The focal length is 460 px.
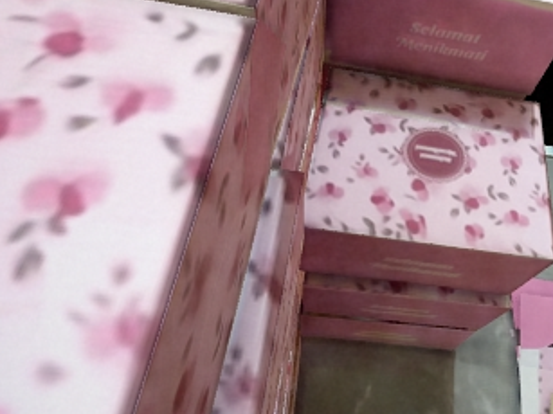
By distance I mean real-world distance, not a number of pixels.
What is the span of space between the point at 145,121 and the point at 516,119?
9.72 inches

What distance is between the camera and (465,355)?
40.6 centimetres

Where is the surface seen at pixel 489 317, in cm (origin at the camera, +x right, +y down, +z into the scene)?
(15.7, 8.2, 31.1)

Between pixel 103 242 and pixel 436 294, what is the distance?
9.79 inches

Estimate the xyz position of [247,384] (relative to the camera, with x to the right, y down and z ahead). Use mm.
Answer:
(-6, 54, 146)

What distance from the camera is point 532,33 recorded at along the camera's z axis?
0.786 ft

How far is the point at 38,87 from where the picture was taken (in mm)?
109

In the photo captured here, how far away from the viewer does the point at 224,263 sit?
0.412 ft

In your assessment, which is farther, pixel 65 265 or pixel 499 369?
pixel 499 369

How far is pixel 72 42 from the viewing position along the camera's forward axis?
4.54 inches

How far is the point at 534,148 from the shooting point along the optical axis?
10.12 inches

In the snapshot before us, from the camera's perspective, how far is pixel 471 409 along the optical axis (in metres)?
0.384

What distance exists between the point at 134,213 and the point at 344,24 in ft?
0.720

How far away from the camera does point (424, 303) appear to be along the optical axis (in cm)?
30.3

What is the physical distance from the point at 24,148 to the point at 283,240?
0.086m

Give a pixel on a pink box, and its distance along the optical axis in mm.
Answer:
(426,306), 310 mm
